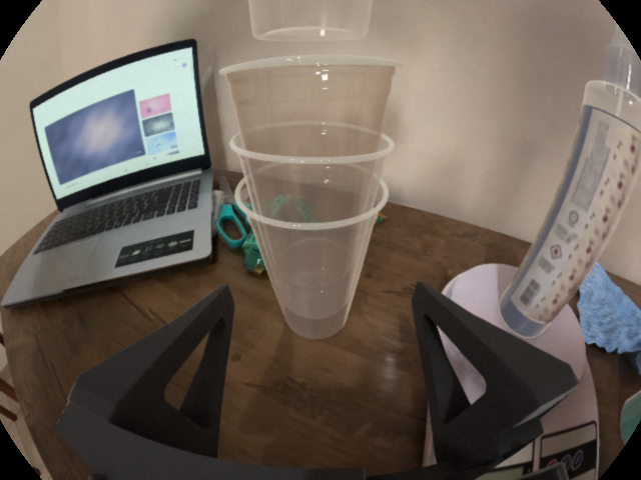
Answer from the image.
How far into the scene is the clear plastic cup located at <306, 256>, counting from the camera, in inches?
4.5 inches
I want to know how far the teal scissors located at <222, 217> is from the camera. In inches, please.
11.6 inches
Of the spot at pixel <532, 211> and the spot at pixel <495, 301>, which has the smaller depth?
the spot at pixel <495, 301>
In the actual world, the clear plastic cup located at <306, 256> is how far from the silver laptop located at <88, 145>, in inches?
18.8 inches
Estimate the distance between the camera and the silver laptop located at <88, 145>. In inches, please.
11.6 inches
